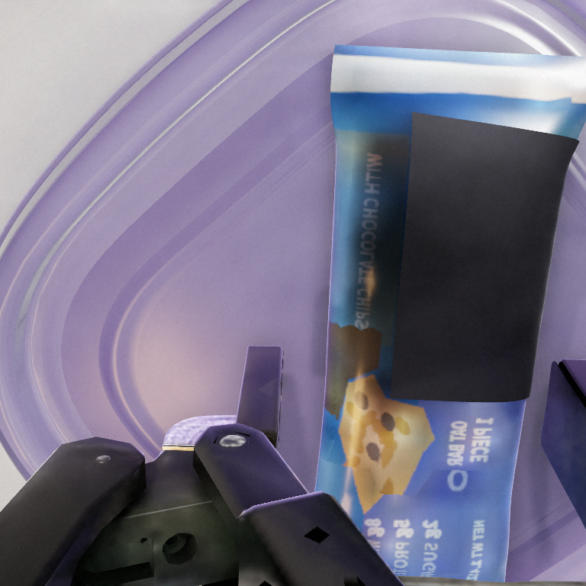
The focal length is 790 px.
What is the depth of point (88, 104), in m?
0.159
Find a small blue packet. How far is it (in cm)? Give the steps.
Position in the image: (472, 173)
Edges: (328, 305), (541, 319)
Size in pixels = sqrt((541 - 328)**2 + (319 - 305)**2) = 213 px
Physical size ~ 4.4 cm
Depth = focal length * physical size / size in pixels = 790 * 4.4 / 213 = 16.3 cm
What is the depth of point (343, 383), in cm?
16.7
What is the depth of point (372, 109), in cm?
14.6
